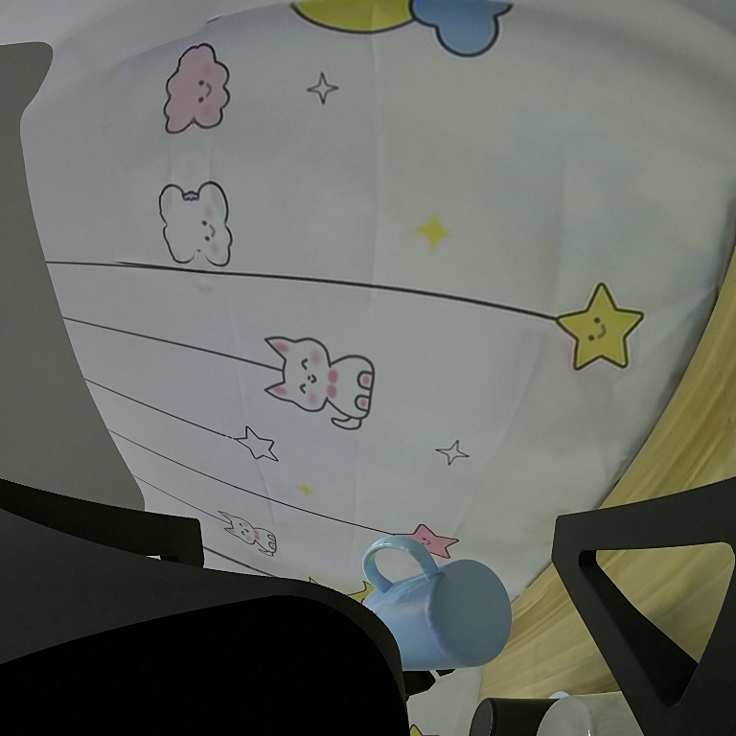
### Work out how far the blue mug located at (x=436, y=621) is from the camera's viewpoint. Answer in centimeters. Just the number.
18.2

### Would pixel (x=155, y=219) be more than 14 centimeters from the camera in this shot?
yes

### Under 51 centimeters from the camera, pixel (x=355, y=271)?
yes

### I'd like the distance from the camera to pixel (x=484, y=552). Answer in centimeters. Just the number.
49.9

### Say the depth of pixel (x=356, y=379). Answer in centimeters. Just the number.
39.8

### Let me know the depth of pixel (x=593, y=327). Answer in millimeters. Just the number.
300

